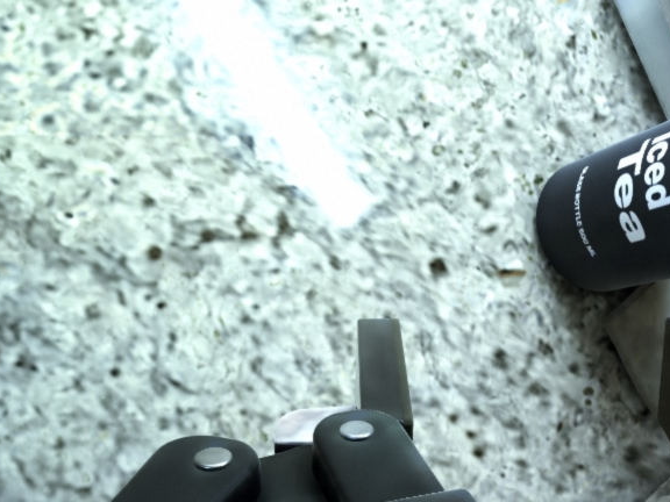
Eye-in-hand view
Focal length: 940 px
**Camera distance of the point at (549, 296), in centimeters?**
Around 47.9 centimeters.

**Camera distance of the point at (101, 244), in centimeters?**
Around 41.8 centimeters.

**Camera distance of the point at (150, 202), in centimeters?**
Around 42.7 centimeters.

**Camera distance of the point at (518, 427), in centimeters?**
Around 46.2 centimeters.

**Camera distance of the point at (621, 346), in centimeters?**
Around 47.7 centimeters.

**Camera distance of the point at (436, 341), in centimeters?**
Around 45.7 centimeters.

